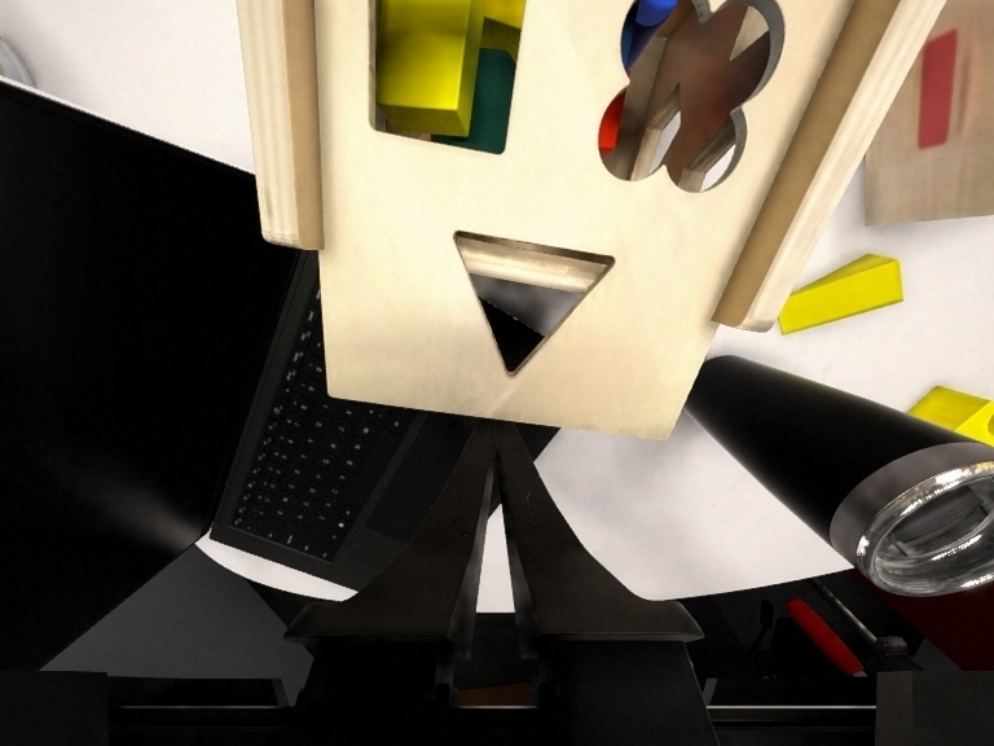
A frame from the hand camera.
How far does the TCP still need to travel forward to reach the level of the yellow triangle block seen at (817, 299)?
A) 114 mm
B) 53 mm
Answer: A
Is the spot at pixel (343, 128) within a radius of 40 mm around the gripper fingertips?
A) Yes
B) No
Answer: B
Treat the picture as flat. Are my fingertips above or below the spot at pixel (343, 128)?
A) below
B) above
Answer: A
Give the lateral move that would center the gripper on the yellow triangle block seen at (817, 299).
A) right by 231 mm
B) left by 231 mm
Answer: A
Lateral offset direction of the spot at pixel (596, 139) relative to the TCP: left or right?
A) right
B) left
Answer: A
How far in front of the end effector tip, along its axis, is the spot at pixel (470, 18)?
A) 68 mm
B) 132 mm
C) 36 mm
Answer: A
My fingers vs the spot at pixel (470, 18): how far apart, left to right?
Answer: Left by 8 mm.
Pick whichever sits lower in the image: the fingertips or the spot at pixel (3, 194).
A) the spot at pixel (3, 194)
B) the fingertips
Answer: B
